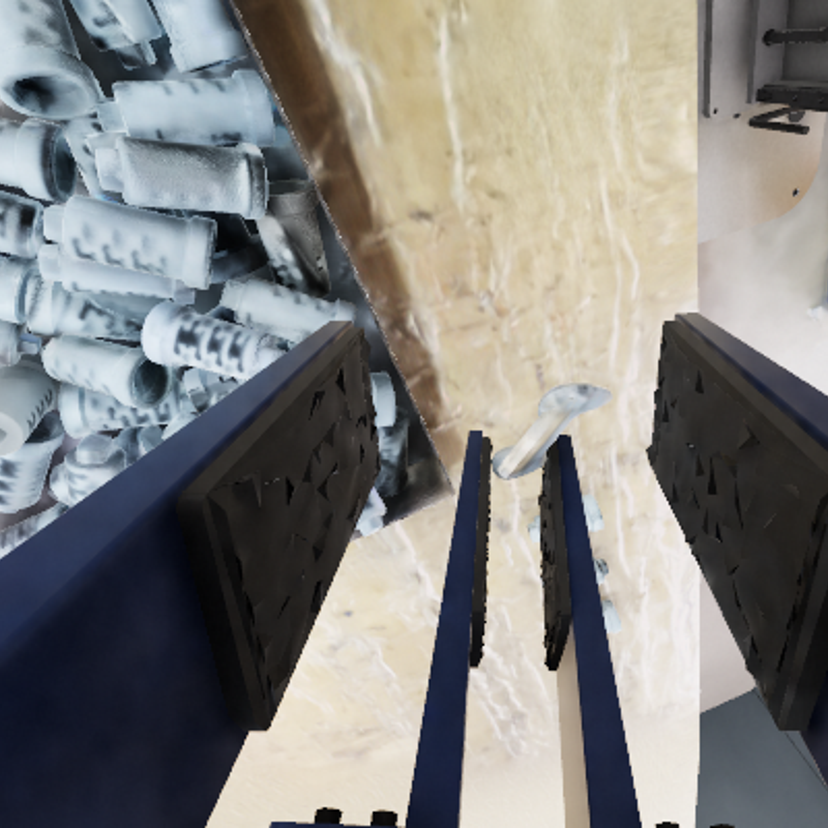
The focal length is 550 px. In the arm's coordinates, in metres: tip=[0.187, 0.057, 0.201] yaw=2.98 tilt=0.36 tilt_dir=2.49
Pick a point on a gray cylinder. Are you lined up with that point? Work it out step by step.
Gray cylinder: pixel (15, 406)
Where the gripper would land: (403, 233)
Error right in the picture ≈ -0.107 m
Error up in the picture ≈ -0.025 m
Picture right, in the arm's axes = (cos(yaw), sin(yaw)) = (cos(2.98), sin(2.98)) = (-0.987, 0.161)
Picture up, in the arm's axes = (-sin(yaw), cos(yaw)) = (-0.161, -0.987)
Move = error right × picture right + error up × picture up = -0.107 × (-0.987, 0.161) + (-0.025) × (-0.161, -0.987) = (0.110, 0.007) m
Target = tip + move = (0.187, 0.057) + (0.110, 0.007) = (0.297, 0.064) m
Distance to move = √(0.110² + 0.007²) = 0.110 m
Lined up (within 0.02 m)? 0.110 ≥ 0.02, so no
